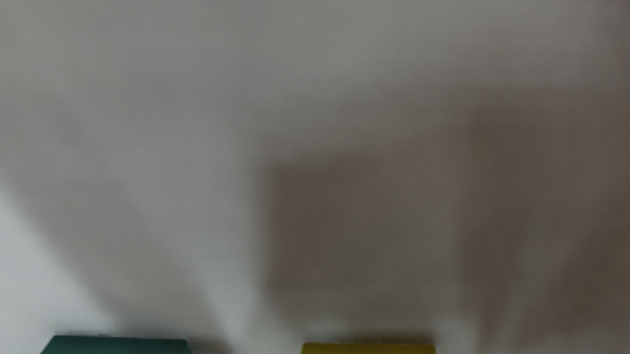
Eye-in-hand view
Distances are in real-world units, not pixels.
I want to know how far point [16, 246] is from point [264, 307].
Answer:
4 cm.
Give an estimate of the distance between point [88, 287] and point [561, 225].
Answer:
9 cm.
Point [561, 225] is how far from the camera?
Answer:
6 cm.
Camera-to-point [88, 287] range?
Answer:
9 cm.
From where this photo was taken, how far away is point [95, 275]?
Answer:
9 cm.
